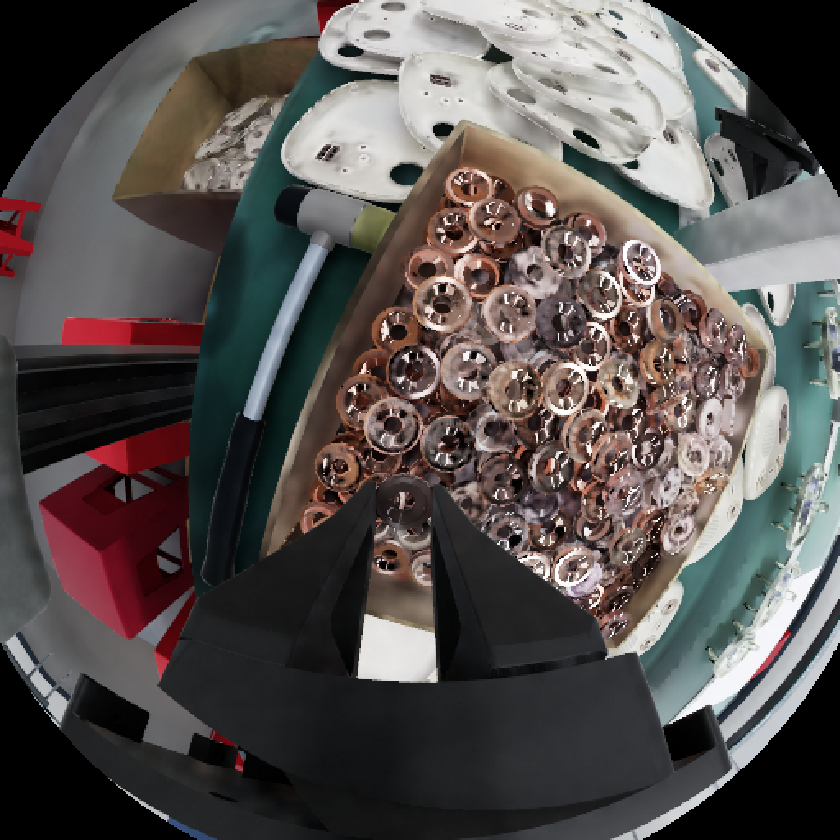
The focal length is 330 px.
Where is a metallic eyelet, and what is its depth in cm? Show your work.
Location: (530, 386)
Opposite edges: (514, 360), (514, 419)
Span in pixels = 419 - 360 = 59 px
Real span ≈ 2.0 cm
Depth = focal length * real span / span in pixels = 330 * 2.0 / 59 = 11.2 cm
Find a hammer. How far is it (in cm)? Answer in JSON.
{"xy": [299, 210], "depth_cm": 13.6}
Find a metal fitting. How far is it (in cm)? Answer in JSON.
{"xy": [650, 274], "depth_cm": 9.9}
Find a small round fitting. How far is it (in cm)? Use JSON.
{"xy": [389, 486], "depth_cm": 10.7}
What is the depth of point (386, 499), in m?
0.109
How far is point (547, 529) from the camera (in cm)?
14.8
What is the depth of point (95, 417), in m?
0.221
